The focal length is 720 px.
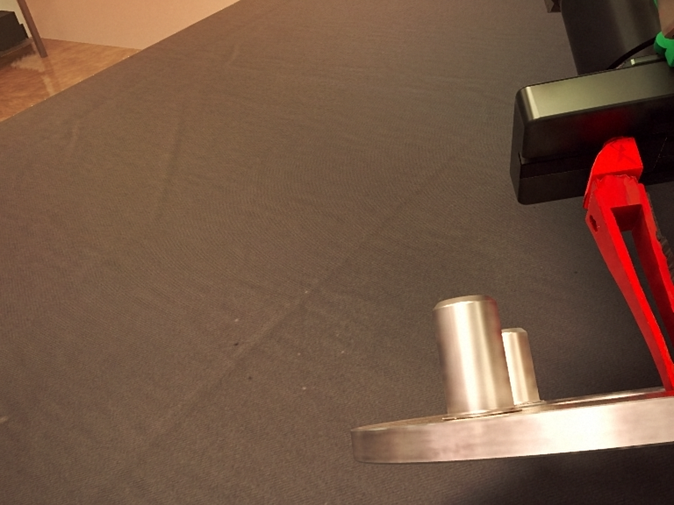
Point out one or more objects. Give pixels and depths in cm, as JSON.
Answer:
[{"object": "silver carrier", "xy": [476, 396], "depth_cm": 14.9}]

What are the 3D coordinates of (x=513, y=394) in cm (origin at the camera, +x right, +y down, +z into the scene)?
(5.8, 4.7, 23.6)

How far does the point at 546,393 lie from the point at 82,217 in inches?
13.65

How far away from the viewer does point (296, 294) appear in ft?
1.299

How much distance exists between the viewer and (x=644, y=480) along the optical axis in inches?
10.57

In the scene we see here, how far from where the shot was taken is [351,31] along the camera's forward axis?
73.9cm

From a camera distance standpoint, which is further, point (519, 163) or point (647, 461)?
point (647, 461)

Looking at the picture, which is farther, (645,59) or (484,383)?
(645,59)

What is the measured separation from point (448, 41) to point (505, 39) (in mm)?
52

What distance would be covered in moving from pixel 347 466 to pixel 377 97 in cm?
36.8

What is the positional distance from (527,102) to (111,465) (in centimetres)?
23.6

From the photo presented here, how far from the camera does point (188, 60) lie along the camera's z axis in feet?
2.455

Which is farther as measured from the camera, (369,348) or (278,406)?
(369,348)

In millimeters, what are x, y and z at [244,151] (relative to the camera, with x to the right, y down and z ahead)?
(-71, -78, 552)

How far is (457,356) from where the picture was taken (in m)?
0.152

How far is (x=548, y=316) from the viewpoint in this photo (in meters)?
0.349

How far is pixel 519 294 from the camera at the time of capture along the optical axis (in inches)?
14.38

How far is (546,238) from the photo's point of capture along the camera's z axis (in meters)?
0.399
